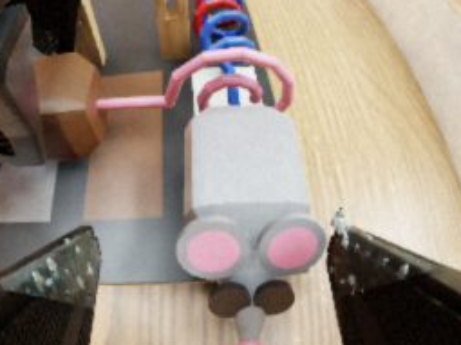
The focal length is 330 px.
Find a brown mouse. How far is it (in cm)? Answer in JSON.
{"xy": [69, 130], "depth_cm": 12.1}
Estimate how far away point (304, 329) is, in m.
0.113
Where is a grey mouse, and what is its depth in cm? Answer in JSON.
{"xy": [241, 228], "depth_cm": 8.8}
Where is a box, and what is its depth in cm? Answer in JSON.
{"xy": [438, 2], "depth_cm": 13.1}
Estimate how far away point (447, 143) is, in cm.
14.6
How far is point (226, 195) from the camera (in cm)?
9.1
